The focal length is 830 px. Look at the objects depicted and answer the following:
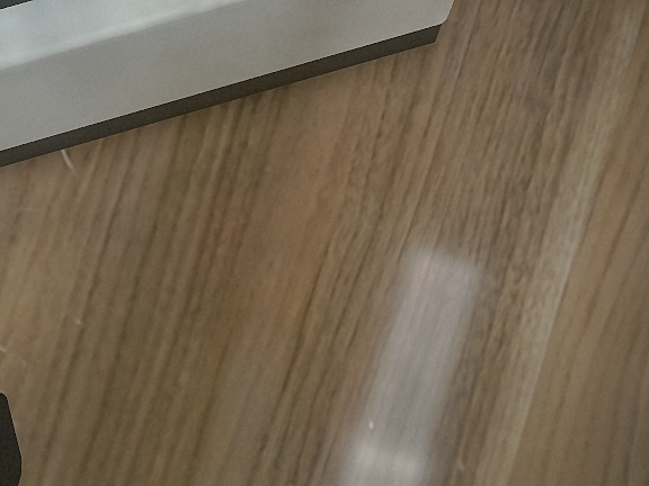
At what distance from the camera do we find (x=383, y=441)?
27.4 centimetres

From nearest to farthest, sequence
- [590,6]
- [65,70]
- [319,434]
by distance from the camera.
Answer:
[65,70]
[319,434]
[590,6]

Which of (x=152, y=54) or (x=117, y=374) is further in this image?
(x=117, y=374)

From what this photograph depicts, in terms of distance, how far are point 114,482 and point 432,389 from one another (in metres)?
0.11

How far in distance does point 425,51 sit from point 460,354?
106 mm

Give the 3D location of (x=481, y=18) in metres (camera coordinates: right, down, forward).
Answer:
(0.055, -0.079, 0.293)

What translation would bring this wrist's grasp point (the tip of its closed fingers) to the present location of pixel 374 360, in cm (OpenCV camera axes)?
(1.5, 1.3, 16.2)

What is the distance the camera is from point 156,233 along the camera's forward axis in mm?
282

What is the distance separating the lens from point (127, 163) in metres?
0.28

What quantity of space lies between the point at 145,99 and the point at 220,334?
81 mm

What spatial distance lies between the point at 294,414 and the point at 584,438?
0.10m

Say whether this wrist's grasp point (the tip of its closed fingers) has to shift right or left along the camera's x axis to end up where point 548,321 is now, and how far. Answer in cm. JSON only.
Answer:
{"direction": "right", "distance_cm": 7.3}

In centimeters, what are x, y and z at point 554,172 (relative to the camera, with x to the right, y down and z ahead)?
(7.9, -2.4, 28.6)

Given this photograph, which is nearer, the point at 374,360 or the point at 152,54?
the point at 152,54

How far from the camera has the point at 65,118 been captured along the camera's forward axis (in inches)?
9.94

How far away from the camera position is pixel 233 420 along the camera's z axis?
0.900 feet

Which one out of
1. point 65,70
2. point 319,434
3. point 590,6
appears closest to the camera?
point 65,70

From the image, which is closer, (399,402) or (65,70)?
(65,70)

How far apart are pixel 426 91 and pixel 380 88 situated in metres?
0.02

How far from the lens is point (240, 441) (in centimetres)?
27.3

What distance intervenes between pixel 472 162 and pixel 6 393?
0.17m

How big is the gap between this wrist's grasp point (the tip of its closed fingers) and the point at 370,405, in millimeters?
163

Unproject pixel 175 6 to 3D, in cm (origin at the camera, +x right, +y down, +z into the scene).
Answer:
(-3.7, -5.9, 20.7)

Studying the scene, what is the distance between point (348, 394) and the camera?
0.905 feet

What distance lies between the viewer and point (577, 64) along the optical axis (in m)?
0.29

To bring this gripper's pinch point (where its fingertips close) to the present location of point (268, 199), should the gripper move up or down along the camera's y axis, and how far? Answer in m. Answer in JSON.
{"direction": "up", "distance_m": 0.041}

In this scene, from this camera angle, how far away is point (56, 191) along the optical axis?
0.28 meters
